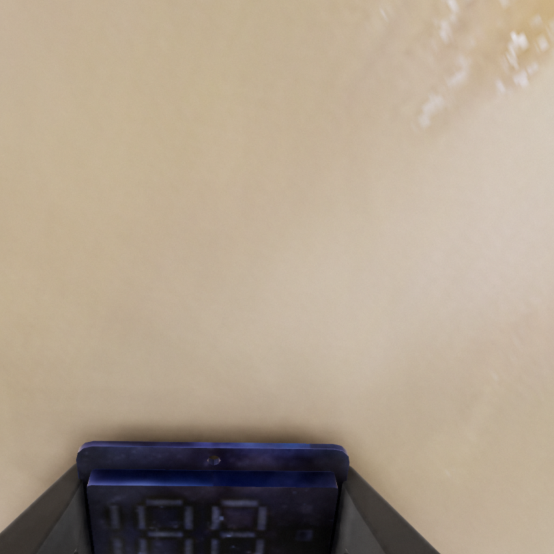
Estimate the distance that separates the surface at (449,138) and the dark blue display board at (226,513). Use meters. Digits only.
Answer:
0.066
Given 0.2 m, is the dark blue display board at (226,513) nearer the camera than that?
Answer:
Yes
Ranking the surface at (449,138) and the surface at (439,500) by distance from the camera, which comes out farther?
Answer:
surface at (439,500)
